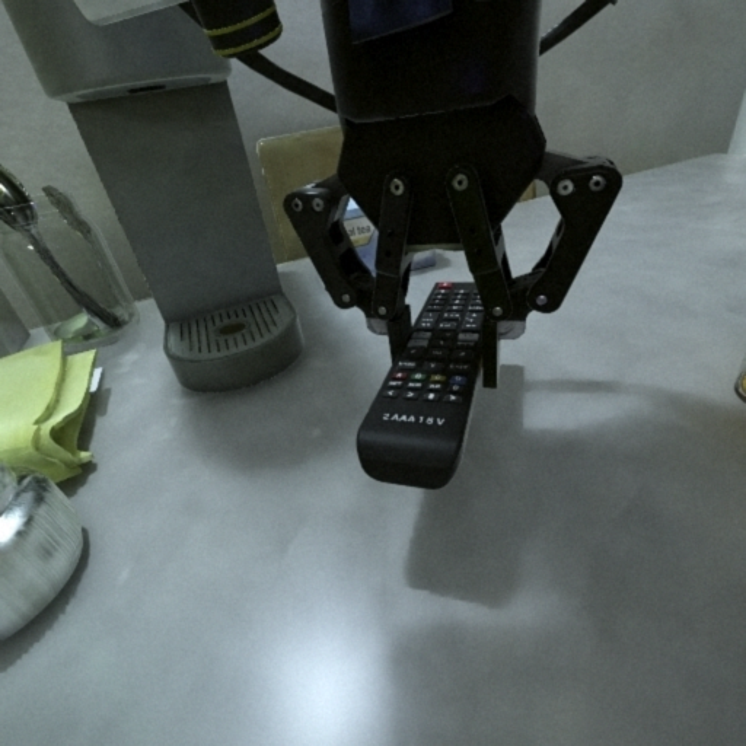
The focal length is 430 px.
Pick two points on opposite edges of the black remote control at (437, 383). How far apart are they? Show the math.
Real size ≈ 4.2 cm
Endpoints: (387, 373), (476, 392)
Apparent size = sqrt((476 - 387)^2 + (392 - 373)^2) = 91 px
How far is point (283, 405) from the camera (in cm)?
29.9
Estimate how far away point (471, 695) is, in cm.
14.5
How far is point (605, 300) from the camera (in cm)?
36.3
